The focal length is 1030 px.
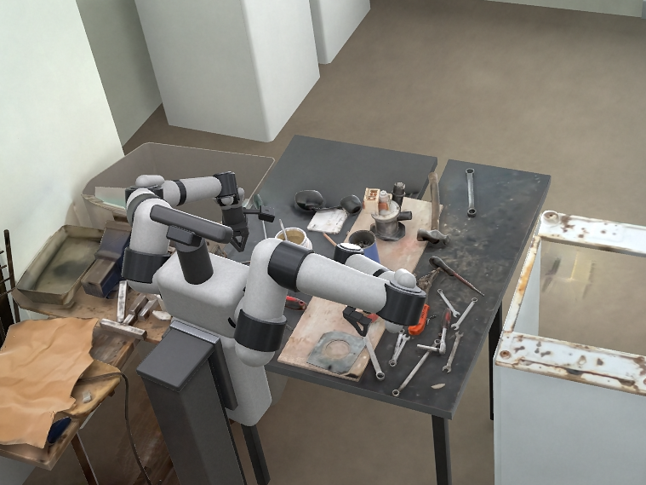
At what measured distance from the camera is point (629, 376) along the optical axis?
2424mm

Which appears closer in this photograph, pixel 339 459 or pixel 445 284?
pixel 445 284

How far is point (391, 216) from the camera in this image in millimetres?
2786

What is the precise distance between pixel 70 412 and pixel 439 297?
994mm

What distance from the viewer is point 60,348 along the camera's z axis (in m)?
2.774

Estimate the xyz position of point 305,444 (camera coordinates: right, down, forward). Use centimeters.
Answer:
(-5.6, 66.2, 336.6)

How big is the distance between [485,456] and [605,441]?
726 millimetres

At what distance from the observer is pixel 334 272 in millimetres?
1925

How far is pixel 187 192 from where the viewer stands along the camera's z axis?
2483 millimetres

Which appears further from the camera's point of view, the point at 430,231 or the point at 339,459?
the point at 339,459

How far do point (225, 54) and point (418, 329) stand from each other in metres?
2.160

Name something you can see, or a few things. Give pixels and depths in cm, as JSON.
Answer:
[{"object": "grey metal plate", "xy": [314, 360], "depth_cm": 254.9}, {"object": "brown paper sheet", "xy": [39, 357], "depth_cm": 277.2}, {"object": "loose metal square tube", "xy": [122, 315], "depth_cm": 283.0}, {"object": "pale wooden board", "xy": [307, 334], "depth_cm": 262.1}]

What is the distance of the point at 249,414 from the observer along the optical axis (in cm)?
223.5

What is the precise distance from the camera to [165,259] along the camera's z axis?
6.974 feet

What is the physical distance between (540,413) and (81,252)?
141.7cm

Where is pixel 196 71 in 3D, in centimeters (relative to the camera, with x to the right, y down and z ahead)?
(-55.7, -75.1, 450.4)

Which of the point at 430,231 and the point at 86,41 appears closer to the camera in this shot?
the point at 430,231

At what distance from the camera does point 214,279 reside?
2.036 metres
